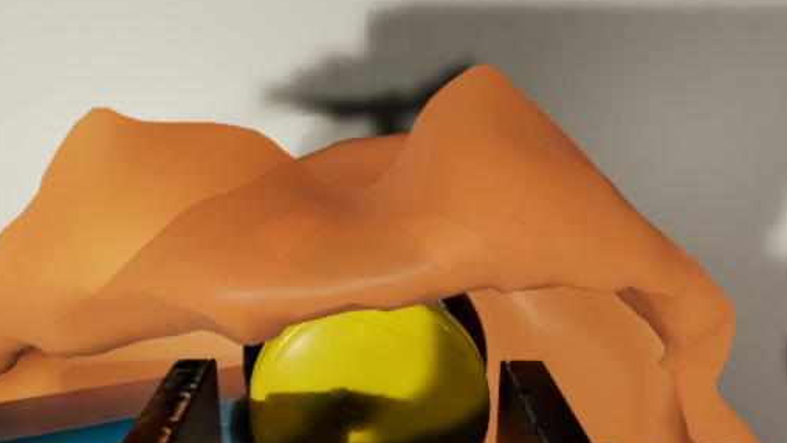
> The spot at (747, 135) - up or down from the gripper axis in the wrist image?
Up.
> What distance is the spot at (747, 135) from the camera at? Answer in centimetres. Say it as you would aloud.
Twenty-two centimetres.
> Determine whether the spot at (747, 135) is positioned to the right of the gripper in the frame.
Yes.
